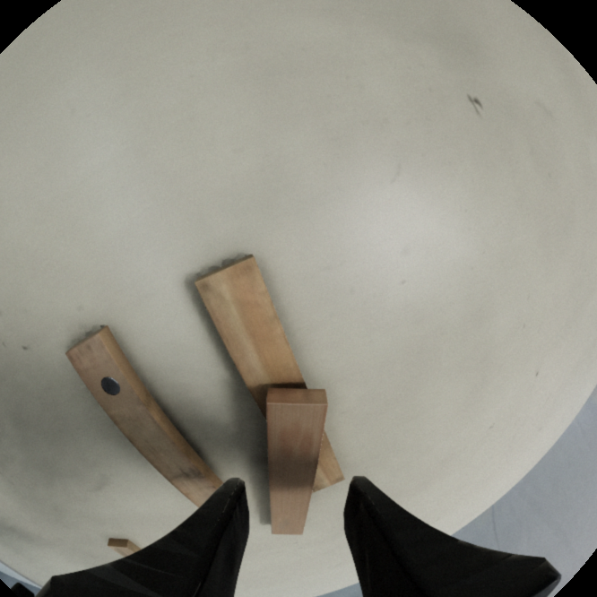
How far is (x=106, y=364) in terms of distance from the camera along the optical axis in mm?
65

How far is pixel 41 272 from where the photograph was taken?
0.192 ft

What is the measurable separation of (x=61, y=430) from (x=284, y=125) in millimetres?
145

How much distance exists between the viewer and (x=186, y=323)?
0.076m

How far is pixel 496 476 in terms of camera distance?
7.72 inches

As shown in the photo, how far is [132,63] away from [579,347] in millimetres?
407

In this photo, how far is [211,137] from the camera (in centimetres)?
6.4

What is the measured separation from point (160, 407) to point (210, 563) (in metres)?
0.061

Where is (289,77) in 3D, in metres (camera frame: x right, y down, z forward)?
(-0.002, -0.069, 0.063)

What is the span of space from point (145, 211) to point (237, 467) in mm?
104

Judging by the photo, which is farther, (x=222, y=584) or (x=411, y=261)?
(x=411, y=261)

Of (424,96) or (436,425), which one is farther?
(436,425)

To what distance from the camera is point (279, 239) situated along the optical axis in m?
0.077

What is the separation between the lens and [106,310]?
68 mm

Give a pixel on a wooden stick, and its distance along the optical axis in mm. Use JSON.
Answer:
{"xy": [286, 445], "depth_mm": 77}

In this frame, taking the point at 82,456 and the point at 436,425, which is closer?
the point at 82,456

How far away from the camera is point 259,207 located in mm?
73

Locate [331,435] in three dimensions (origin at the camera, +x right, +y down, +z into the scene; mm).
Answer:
(14, 58, 103)
